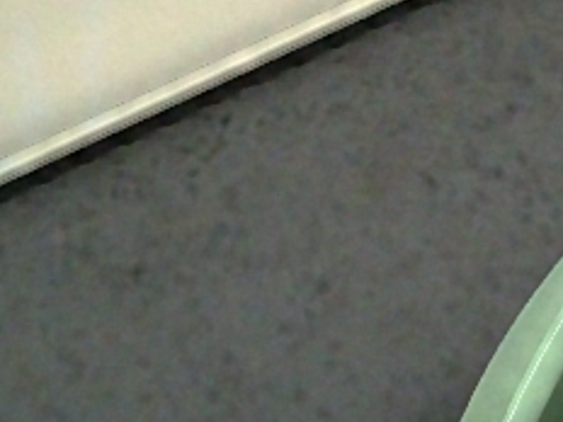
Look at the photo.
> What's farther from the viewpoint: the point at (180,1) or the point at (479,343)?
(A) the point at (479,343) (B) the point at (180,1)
B
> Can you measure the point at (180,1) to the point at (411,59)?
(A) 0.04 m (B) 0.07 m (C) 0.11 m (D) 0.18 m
B
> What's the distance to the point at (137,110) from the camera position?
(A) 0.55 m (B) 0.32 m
B
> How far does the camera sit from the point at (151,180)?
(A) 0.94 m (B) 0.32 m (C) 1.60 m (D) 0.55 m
B
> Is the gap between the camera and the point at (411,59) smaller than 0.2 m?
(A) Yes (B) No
B
